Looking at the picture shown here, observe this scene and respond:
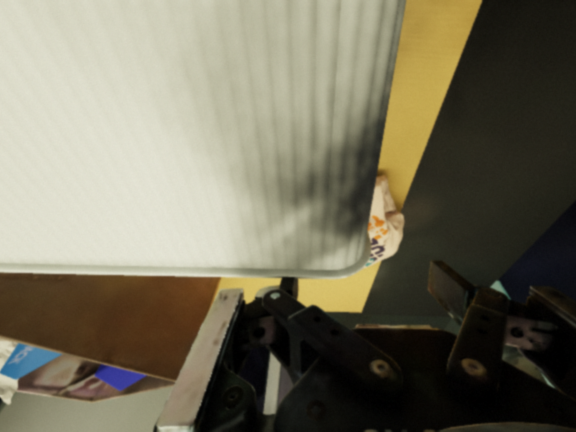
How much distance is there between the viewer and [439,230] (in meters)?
1.475

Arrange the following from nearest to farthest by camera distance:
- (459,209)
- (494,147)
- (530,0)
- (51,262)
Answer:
(51,262)
(530,0)
(494,147)
(459,209)

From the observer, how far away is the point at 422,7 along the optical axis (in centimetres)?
25.3

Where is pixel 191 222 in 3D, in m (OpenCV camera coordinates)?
(-0.044, 0.003, 0.119)

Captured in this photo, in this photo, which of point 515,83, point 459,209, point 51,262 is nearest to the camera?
point 51,262

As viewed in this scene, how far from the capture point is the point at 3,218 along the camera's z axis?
0.128 meters

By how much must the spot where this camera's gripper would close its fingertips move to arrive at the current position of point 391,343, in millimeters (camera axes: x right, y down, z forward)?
(-16, 9, -84)

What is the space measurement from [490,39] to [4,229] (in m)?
1.296

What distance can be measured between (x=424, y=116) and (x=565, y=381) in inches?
13.67

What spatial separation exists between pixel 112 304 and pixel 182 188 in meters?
0.405

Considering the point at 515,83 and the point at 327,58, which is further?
the point at 515,83

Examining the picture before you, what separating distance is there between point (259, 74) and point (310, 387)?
0.095 m

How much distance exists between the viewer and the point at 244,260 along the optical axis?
13.4 cm

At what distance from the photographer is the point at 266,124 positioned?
84mm

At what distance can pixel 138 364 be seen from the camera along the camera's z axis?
1.304 ft

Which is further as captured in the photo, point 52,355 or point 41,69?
point 52,355

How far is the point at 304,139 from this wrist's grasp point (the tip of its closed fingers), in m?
0.110

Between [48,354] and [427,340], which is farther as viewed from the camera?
[48,354]

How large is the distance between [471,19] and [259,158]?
0.347m

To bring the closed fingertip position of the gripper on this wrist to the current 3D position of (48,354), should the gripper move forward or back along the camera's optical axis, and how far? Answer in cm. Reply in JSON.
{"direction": "forward", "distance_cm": 25.1}

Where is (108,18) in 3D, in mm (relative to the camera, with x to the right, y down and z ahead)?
(-48, -55, 72)

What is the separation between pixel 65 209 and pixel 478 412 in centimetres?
17.1

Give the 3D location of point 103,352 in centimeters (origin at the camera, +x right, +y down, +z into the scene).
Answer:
(-25.9, 19.7, 37.4)

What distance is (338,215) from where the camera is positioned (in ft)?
0.351

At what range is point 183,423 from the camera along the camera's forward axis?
0.183 ft

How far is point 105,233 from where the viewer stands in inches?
5.10

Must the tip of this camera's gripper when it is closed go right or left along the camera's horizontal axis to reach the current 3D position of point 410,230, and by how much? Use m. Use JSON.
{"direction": "right", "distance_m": 0.792}
